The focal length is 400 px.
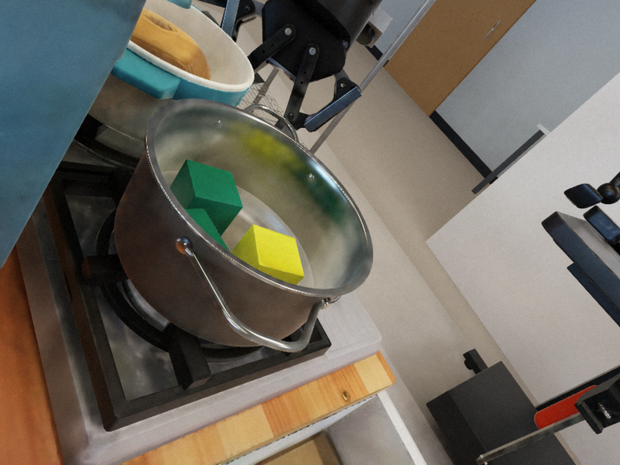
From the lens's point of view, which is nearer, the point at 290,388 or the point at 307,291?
the point at 307,291

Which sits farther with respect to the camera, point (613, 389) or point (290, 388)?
point (613, 389)

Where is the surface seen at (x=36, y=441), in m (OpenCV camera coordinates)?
(-0.109, 0.083, 0.162)

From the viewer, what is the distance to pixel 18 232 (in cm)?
13.4

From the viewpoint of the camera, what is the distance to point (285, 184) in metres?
0.266

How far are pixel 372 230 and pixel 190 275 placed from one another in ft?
5.487

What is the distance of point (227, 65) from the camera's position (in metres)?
0.317

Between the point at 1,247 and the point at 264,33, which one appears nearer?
the point at 1,247

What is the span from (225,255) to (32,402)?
0.108 metres

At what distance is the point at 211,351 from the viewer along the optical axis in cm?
20.1

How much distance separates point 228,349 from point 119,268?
0.220ft

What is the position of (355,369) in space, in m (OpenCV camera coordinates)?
(0.034, 0.102, 0.295)

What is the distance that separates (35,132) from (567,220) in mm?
429

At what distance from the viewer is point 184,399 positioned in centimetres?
18.2

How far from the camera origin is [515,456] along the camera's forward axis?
1057mm

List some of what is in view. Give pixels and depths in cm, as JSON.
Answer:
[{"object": "metal pot", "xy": [159, 227], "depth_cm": 16.0}]

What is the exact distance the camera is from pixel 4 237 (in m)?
0.133

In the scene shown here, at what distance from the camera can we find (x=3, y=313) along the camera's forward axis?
185 mm
